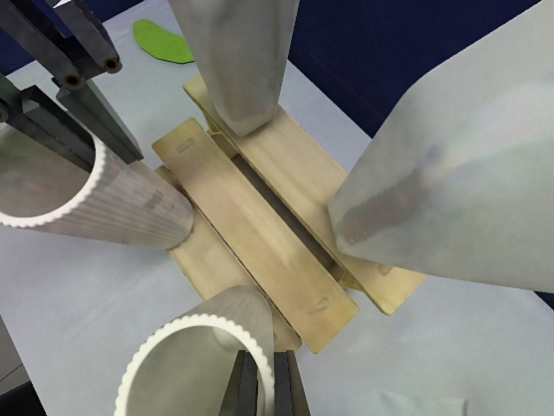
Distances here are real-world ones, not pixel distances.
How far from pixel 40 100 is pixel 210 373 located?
0.785ft

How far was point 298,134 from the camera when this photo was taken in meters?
0.260

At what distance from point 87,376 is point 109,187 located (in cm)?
34.6

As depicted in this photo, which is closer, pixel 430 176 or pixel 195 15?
pixel 430 176

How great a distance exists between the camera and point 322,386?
1.228ft

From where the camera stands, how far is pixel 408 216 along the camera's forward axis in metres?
0.091

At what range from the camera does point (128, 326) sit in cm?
37.6

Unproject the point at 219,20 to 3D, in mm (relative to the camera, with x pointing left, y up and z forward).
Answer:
(28, 91, 113)

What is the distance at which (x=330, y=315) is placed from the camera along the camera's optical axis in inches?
11.20

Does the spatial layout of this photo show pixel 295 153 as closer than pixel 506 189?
No

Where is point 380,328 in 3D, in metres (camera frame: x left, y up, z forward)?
(-0.145, -0.166, 0.391)

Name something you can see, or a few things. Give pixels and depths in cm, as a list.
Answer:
- white faceted vase [247,26]: 12.1 cm

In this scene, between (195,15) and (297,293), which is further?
(297,293)

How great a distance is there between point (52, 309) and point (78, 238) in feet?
0.329

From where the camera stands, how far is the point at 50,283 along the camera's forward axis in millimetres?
381

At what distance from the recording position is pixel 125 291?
1.260 ft

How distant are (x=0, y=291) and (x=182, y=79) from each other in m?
0.436

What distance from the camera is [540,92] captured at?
4.9cm
